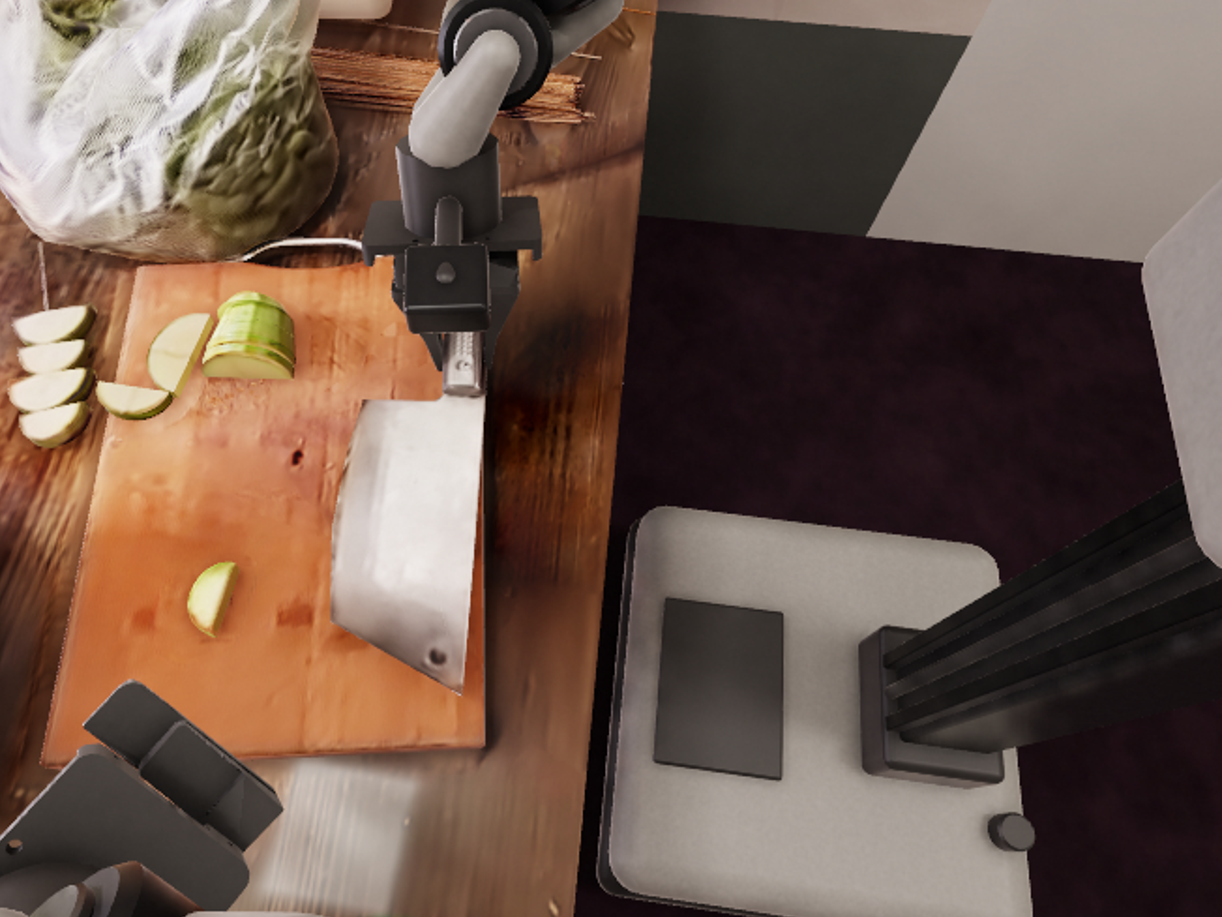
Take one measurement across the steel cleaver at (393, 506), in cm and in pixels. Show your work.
Real span ≈ 8.5 cm
Opposite edges: (337, 502), (477, 514)
Apparent span = √((477 − 337)² + (514 − 502)²) = 141 px
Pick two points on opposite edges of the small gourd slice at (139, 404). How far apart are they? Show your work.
Real span ≈ 4.6 cm
Opposite edges: (97, 398), (166, 408)
Apparent span = √((166 − 97)² + (408 − 398)²) = 70 px
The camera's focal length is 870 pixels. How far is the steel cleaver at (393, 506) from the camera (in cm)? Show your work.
Depth = focal length × real span / apparent span = 870 × 8.5 / 141 = 52.4 cm
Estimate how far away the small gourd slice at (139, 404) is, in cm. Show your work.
Depth = focal length × real span / apparent span = 870 × 4.6 / 70 = 57.2 cm
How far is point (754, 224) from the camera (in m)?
1.603
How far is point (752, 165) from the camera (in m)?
1.475
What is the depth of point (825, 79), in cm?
130.3
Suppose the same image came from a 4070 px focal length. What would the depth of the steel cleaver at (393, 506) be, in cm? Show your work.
Depth = focal length × real span / apparent span = 4070 × 8.5 / 141 = 245.4 cm
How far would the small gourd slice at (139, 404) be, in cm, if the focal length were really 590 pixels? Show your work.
Depth = focal length × real span / apparent span = 590 × 4.6 / 70 = 38.8 cm
